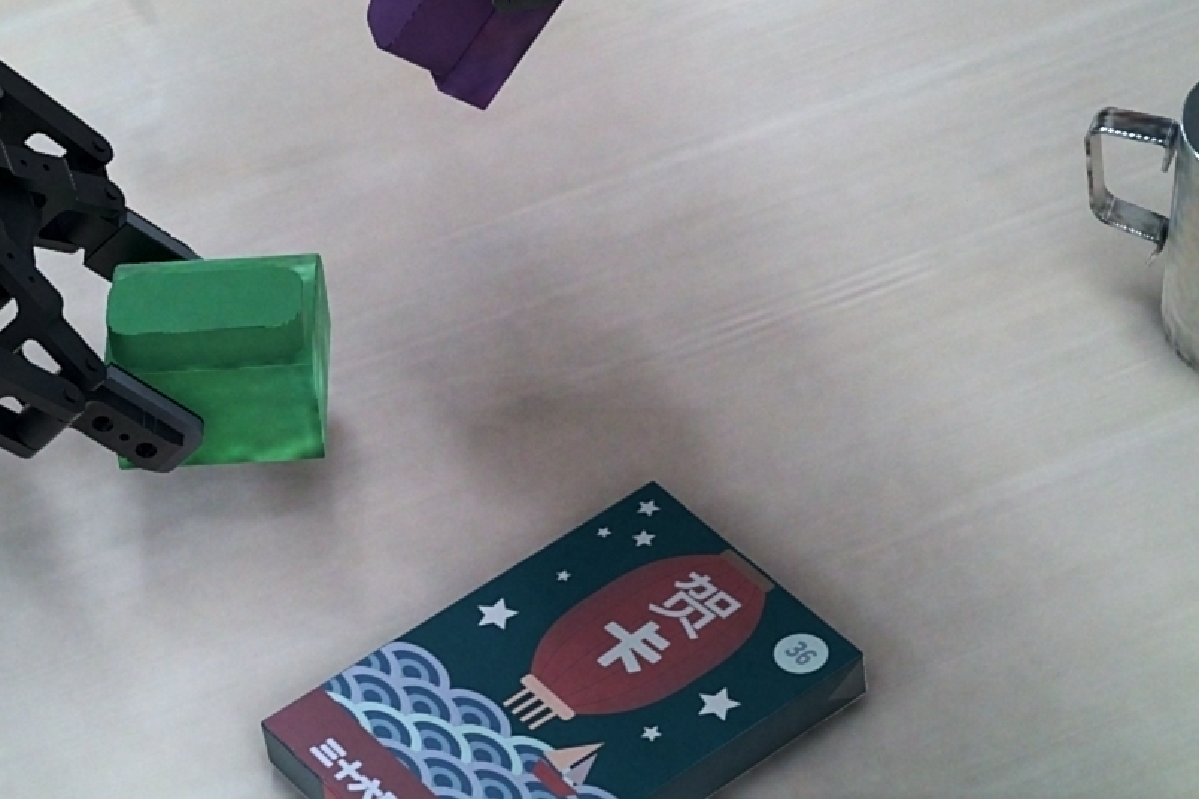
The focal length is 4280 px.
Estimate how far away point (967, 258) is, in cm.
137.2
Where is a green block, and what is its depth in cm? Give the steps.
Position in the image: (249, 354)
Edges: (213, 259), (224, 463)
Size in pixels = sqrt((224 - 213)**2 + (463 - 259)**2) = 204 px
True size ~ 6.3 cm
Depth = focal length * true size / size in pixels = 4280 * 6.3 / 204 = 132.2 cm
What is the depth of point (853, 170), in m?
1.408
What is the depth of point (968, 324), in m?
1.349
